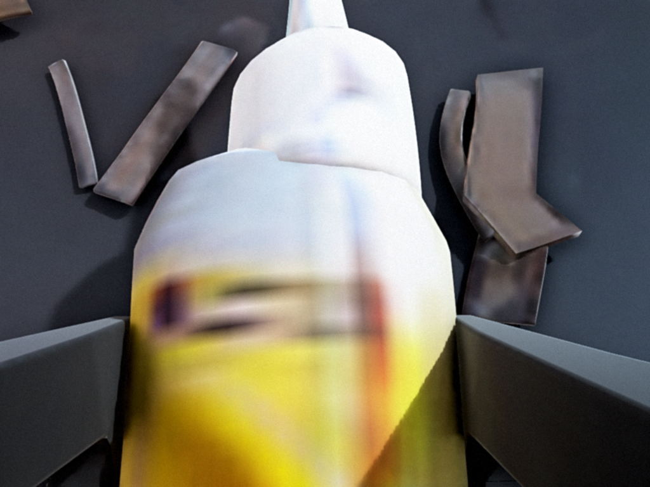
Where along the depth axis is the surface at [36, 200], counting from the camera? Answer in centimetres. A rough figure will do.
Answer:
12 cm
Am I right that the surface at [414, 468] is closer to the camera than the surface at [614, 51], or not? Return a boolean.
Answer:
true
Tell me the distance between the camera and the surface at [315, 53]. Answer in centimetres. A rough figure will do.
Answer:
9 cm
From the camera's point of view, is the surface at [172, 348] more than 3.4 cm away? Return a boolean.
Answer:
true
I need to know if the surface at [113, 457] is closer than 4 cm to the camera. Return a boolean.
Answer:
false
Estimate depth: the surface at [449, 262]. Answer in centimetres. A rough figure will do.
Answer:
8 cm
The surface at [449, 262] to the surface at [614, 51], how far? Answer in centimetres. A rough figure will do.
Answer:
7 cm
